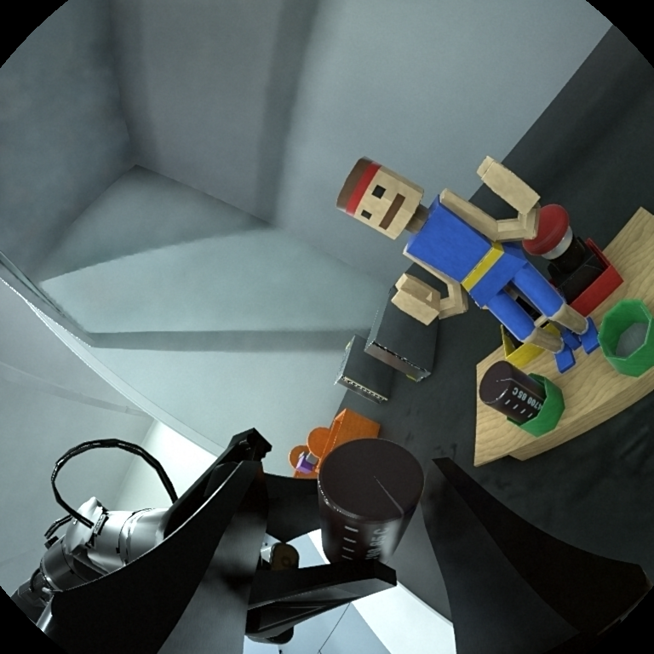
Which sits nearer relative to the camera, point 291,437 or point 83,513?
point 83,513

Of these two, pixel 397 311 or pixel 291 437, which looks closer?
pixel 397 311

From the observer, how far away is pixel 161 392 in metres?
0.723

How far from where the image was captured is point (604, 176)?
0.167 metres

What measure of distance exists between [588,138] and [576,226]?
0.504 ft

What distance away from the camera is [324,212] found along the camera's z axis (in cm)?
86.8

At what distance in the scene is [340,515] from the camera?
0.058 metres

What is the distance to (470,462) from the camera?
0.220 m

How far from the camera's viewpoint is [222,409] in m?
0.755

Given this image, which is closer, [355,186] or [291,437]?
[355,186]

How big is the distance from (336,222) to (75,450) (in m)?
0.890

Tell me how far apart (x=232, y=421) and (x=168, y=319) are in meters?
0.370

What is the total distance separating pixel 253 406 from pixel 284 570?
2.465 ft

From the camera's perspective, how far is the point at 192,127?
728mm

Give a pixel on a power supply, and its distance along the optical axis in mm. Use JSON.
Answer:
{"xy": [376, 385], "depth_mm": 513}

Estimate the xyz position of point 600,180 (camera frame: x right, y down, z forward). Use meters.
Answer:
(0.285, -0.153, 0.173)

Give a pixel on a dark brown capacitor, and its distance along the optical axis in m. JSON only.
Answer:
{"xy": [384, 481], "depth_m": 0.065}

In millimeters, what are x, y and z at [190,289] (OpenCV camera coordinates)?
(-443, -120, 854)

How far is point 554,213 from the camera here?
0.126 meters
